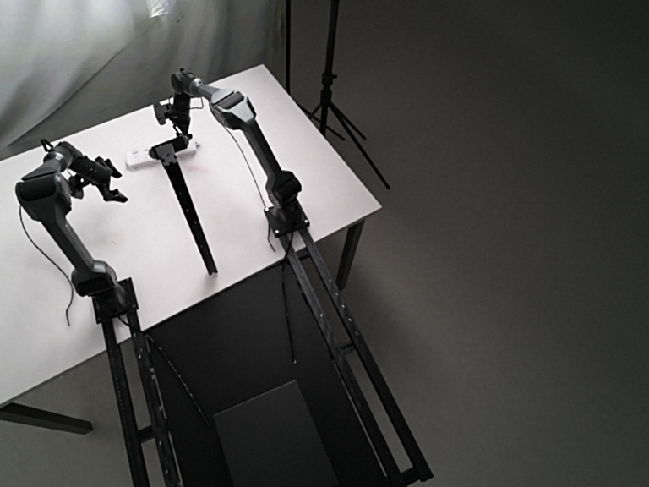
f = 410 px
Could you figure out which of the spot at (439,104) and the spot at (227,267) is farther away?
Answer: the spot at (439,104)
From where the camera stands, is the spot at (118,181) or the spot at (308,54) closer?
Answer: the spot at (118,181)
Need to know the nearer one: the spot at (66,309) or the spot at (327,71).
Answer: the spot at (66,309)
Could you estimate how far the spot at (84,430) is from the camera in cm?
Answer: 162 cm
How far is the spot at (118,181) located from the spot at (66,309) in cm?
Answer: 49 cm
